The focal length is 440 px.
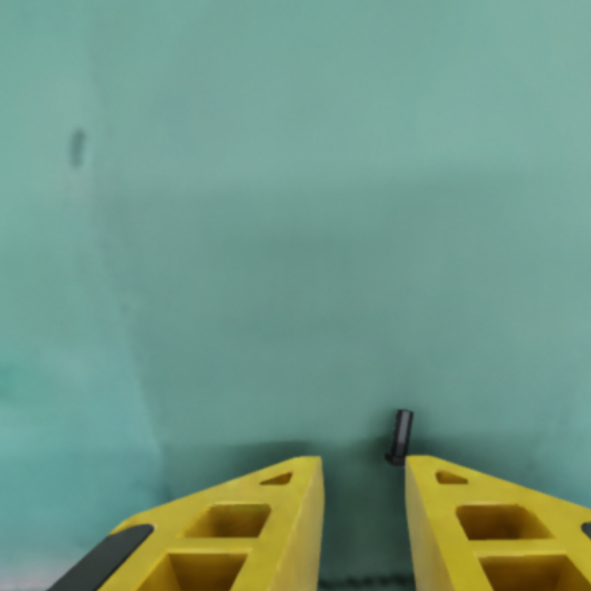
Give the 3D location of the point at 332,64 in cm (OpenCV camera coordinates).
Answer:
(0.9, -4.9, 9.9)

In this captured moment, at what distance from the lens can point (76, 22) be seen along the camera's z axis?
10.6cm

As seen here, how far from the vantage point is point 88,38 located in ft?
0.35

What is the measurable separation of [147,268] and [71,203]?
0.071 ft

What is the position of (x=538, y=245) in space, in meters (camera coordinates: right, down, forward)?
(0.054, -0.011, 0.093)

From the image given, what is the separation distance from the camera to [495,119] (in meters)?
0.09

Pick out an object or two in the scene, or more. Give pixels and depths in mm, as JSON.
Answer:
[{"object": "black screw", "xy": [400, 455], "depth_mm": 91}]

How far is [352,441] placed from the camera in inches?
3.84

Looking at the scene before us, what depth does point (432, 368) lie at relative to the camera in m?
0.10

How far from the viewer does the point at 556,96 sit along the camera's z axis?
9.3 cm

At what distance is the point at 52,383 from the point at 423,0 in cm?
11.8

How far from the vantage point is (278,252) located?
0.10 meters

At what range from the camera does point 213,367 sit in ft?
0.33

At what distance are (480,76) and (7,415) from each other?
0.13m

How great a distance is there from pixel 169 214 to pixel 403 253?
53 millimetres
